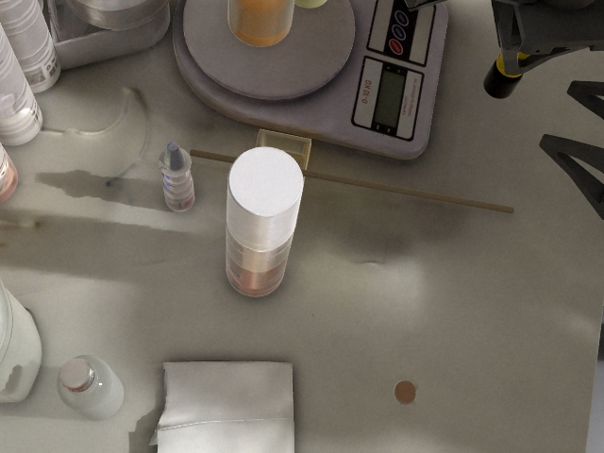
| camera-to-pink bottle seen at (264, 272) distance | 58 centimeters |
| depth reading for the spot at (335, 427) | 61 centimeters |
| depth excess of the black bottle seen at (499, 86) over the spot at (521, 14) | 12 centimeters |
